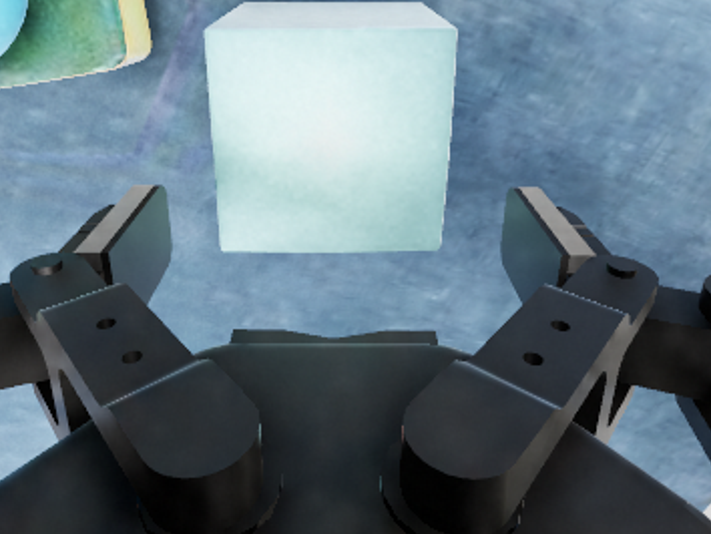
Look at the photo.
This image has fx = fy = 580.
**How far does the camera sit from the pale cube near <326, 91>? Roughly is fine.**
16cm

**How far does the spot at <565, 25> lie from the point of view of this shot? Roughly is fine.**
22cm

**The spot at <543, 440> and the spot at <131, 5>: which one is nearer to the camera?**
the spot at <543, 440>

**What distance is the spot at <489, 3> from the camera at? Roughly is fine.**
21cm

**Work out how far the spot at <290, 312> is from the camera's viewpoint. Roughly is fine.**
28cm

**In terms of depth, which comes first from the camera: the spot at <631, 233> or the spot at <282, 482>?**
the spot at <282, 482>

**Say how far the pale cube near <326, 91> is from the spot at <631, 233>. Roughly is fine.**
17cm

